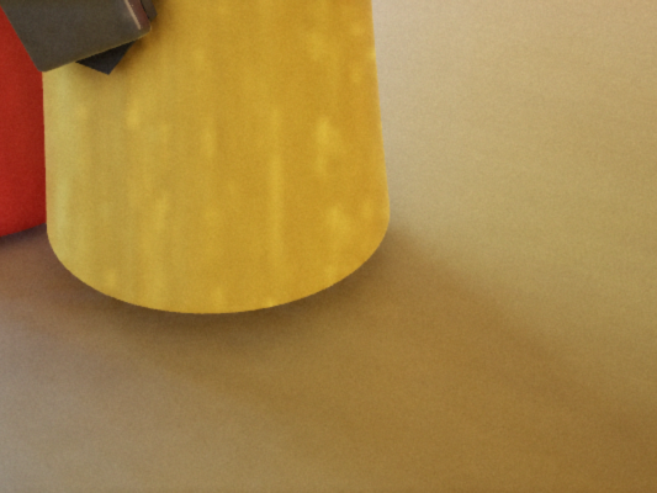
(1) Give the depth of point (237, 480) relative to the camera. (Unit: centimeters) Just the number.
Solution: 13.8
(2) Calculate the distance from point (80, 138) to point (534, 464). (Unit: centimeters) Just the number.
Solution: 9.8
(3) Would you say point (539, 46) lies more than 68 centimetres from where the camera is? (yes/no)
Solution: No
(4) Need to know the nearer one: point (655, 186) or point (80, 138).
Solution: point (80, 138)
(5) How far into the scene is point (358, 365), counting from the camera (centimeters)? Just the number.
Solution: 16.2
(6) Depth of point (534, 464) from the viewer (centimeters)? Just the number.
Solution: 14.4
